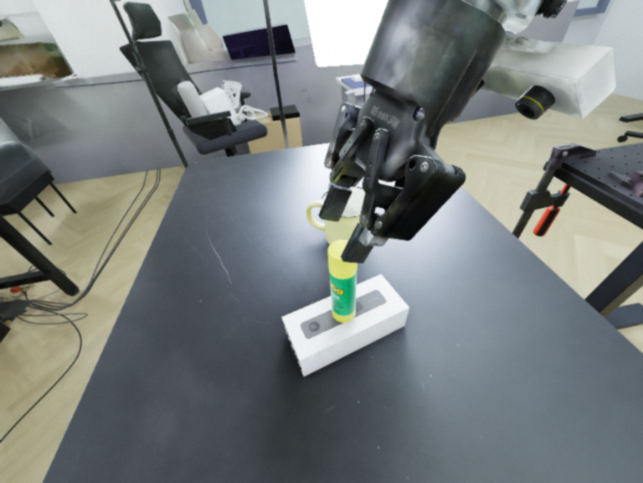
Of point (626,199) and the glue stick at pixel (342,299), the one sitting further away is point (626,199).
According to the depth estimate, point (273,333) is 38.2 cm from the camera.
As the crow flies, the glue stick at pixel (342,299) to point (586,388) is 29.6 cm.
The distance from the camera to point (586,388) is 30.5 cm.
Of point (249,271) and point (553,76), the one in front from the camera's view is point (553,76).
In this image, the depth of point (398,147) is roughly 17.5 cm.
